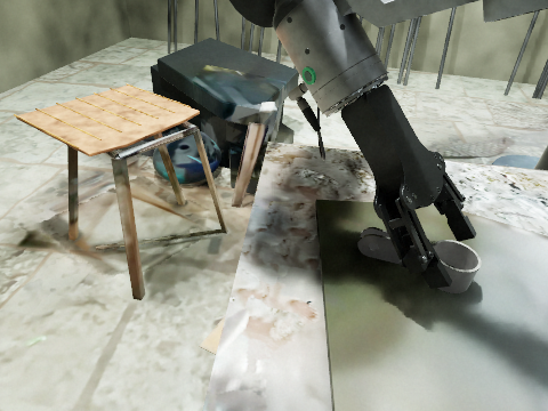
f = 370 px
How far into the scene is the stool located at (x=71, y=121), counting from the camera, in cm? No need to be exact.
118 cm
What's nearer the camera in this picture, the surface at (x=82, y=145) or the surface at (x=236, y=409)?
the surface at (x=236, y=409)
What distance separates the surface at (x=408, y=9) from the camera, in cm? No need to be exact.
23 cm
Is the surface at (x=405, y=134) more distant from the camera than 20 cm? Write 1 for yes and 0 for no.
1
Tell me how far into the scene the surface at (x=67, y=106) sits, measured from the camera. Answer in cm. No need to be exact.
127 cm
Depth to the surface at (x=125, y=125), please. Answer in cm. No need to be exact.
119 cm
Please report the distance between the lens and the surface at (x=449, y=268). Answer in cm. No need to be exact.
29 cm
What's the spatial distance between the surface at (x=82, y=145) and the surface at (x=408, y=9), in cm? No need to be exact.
105 cm
